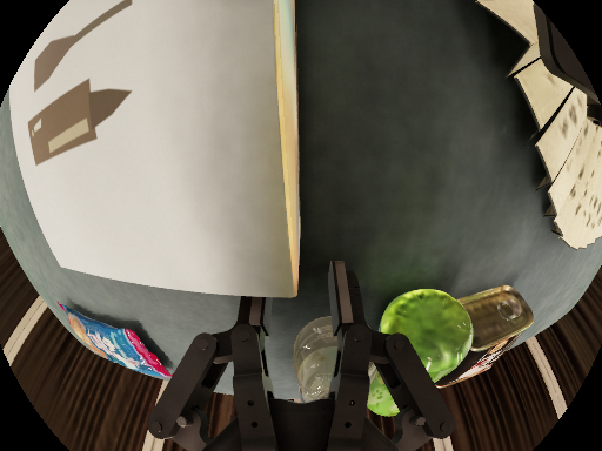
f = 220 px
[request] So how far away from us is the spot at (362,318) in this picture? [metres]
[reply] 0.098 metres
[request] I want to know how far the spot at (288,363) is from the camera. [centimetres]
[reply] 21.1 centimetres
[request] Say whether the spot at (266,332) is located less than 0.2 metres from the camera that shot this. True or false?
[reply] True
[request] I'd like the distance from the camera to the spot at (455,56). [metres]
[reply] 0.070 metres
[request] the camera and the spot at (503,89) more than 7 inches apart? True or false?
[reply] False
